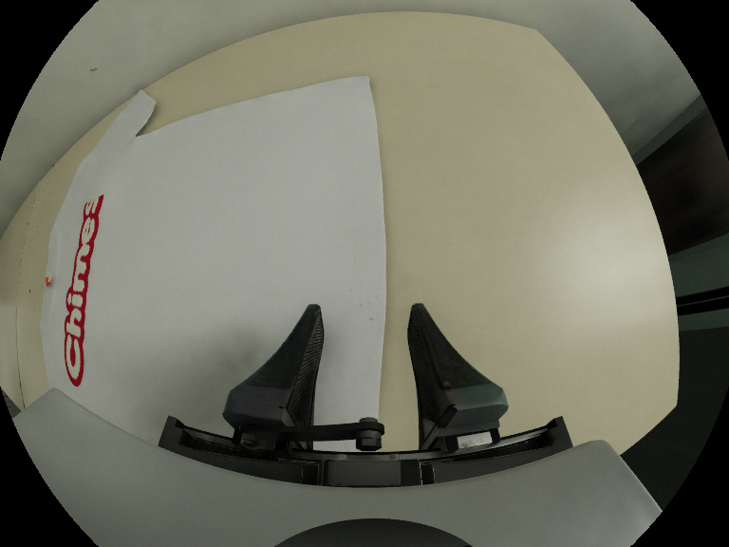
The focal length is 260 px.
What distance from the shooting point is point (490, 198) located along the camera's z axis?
0.210 metres

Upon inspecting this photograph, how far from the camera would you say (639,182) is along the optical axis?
0.206 metres

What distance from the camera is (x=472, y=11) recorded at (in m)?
0.276

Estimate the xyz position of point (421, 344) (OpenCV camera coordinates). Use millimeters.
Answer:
(26, 32, 114)

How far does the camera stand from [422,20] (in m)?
0.279

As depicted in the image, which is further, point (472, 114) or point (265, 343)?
point (472, 114)

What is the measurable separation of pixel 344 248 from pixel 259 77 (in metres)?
0.277

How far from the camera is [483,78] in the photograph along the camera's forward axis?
0.797ft

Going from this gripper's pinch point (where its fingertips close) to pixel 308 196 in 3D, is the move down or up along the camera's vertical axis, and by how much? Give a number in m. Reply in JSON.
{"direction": "up", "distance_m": 0.090}

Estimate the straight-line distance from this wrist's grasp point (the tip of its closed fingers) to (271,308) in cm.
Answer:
9.5

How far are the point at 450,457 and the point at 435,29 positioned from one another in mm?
490

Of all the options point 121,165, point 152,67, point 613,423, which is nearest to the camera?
point 613,423

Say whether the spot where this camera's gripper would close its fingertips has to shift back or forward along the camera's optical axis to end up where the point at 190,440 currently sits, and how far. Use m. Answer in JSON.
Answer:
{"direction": "back", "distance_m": 0.065}

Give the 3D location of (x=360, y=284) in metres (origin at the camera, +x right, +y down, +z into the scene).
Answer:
(-0.003, 0.008, 0.198)

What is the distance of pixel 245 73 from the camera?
0.879 ft

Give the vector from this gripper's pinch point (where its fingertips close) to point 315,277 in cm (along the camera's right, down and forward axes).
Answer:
(-3.9, -2.0, 6.2)

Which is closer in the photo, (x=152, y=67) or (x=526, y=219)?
(x=526, y=219)

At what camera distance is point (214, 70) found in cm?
28.0

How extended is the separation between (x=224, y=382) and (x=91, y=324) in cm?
24.2

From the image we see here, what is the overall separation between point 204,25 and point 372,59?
0.314 metres

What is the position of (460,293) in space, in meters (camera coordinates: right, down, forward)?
(0.075, 0.016, 0.195)

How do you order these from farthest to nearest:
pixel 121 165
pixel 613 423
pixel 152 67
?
pixel 152 67, pixel 121 165, pixel 613 423

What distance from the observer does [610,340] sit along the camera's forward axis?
0.175 m

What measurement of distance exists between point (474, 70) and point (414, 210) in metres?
0.233

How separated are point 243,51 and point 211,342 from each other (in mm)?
430

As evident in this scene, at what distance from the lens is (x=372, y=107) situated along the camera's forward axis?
234 mm

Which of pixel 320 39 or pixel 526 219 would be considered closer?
pixel 526 219
